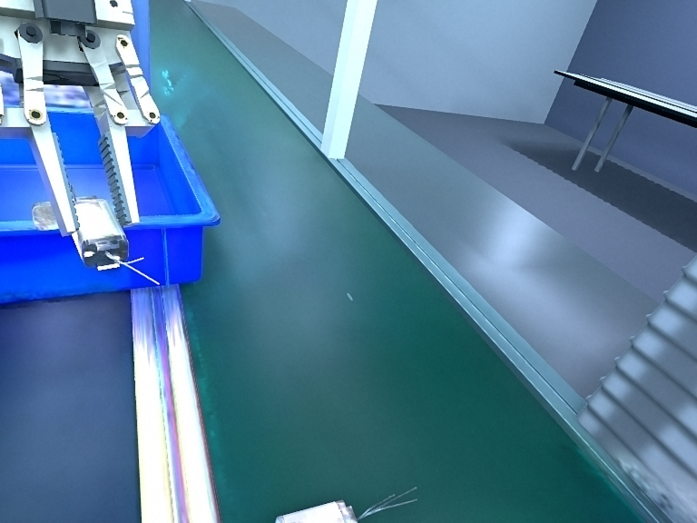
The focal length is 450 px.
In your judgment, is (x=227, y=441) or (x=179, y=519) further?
(x=227, y=441)

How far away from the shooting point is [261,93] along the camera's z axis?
1136 millimetres

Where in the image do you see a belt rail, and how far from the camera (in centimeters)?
(157, 368), 34.2 centimeters

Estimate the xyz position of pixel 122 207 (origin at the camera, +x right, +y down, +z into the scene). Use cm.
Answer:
(-13.5, -3.2, 26.8)

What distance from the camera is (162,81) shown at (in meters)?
1.04

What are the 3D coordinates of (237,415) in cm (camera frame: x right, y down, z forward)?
(-8.2, 11.3, 33.1)

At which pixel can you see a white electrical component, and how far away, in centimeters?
(93, 235), 26.2 centimeters

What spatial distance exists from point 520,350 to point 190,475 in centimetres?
32.4

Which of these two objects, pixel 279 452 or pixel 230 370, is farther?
pixel 230 370

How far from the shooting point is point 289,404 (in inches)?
13.75

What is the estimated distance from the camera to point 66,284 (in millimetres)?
378

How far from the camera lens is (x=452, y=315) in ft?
1.62

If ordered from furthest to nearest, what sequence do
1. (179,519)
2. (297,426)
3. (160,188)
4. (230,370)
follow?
(160,188) > (230,370) > (297,426) > (179,519)

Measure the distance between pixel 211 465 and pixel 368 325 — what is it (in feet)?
0.66

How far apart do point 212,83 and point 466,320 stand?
0.94 metres

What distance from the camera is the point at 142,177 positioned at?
1.942 feet

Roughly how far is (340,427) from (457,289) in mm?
252

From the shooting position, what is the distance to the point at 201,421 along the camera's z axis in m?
0.31

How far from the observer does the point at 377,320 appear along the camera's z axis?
46.0 centimetres
